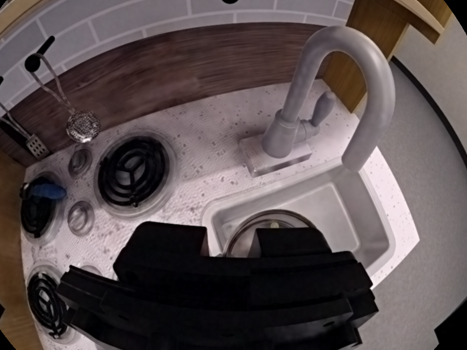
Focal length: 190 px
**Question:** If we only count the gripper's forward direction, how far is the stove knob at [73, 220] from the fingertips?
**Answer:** Looks like 40 mm.

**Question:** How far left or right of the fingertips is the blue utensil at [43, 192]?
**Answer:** For the blue utensil at [43, 192]: 283 mm left.

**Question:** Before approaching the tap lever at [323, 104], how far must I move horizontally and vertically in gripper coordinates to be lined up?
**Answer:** The alignment correction needed for the tap lever at [323, 104] in the end effector's frame is 109 mm right and 120 mm up.

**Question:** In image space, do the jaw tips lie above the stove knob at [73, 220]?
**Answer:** No.

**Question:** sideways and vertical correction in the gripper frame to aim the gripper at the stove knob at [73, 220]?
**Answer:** It's 209 mm left and 15 mm down in the gripper's frame.

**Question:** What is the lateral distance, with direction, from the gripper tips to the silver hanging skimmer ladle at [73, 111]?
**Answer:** That's 182 mm left.

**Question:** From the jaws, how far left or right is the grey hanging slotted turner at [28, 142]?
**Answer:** It comes to 288 mm left.

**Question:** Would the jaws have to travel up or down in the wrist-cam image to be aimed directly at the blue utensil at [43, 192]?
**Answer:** Up, in its own frame.

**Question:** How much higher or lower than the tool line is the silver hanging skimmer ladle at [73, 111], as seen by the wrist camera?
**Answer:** Jog 123 mm up.

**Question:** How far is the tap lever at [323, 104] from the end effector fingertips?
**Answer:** About 189 mm from the tap lever at [323, 104].

